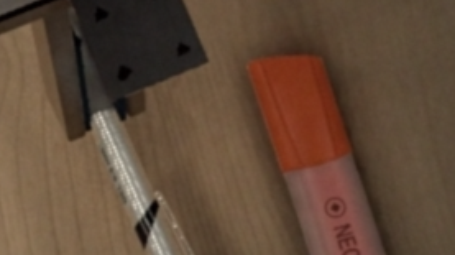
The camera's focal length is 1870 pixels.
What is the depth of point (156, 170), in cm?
64.5
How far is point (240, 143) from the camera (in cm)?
64.6
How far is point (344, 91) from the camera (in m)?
0.649
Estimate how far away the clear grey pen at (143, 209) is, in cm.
59.1
